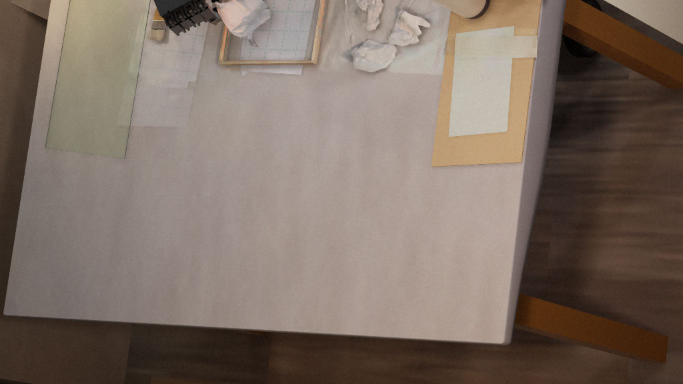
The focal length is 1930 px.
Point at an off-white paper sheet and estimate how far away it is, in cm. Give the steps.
Position in the image: (487, 91)
Opposite edges: (477, 134), (483, 58)
Size in the image = sqrt((483 - 477)^2 + (134 - 58)^2) = 76 px
True size ≈ 18.2 cm
Distance = focal length * true size / size in the image = 1930 * 18.2 / 76 = 462.2 cm
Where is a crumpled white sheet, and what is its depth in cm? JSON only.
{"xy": [234, 15], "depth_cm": 490.2}
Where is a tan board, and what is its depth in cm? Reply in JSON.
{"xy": [471, 145], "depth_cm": 446.7}
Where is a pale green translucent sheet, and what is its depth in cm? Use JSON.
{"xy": [97, 119], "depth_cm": 521.4}
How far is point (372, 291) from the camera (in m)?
4.56
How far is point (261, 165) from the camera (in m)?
4.84
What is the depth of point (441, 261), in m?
4.46
